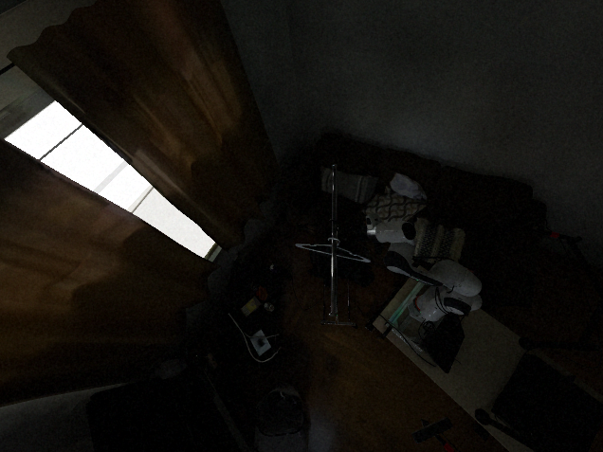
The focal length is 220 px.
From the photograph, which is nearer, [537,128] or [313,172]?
[537,128]

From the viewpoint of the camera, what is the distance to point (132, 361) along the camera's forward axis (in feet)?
4.960

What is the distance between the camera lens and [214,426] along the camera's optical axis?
1654mm

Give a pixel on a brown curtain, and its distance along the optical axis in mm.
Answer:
(143, 59), 914 mm

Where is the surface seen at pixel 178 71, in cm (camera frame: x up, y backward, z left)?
(73.4, -103.2, 58.2)

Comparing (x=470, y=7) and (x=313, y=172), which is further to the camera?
(x=313, y=172)

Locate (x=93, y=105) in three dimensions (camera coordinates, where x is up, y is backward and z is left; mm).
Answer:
(469, -846, 810)

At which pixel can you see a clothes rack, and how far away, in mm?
(333, 300), 885 mm

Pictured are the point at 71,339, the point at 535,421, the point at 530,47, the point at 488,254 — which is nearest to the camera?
the point at 71,339

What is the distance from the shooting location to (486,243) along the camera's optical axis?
6.686ft

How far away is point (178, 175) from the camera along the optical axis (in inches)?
48.44

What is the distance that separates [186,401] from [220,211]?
1494mm

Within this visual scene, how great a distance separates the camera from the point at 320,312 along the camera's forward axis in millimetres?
2401

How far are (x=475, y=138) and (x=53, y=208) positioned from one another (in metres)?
2.695

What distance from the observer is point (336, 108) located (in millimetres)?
2230

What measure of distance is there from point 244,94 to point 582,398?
8.996ft

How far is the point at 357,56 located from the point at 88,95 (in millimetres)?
1768

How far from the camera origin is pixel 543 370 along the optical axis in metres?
1.318

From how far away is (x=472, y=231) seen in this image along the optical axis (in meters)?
2.096
